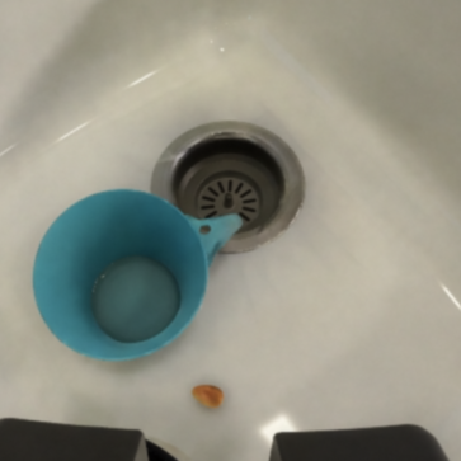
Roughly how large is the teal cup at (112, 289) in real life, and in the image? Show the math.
Physical size: about 9.6 cm
Endpoints: (80, 354), (159, 197)
Apparent size = sqrt((159 - 80)^2 + (354 - 197)^2) = 176 px
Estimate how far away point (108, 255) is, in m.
0.282
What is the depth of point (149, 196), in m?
0.244
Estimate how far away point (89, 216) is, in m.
0.251
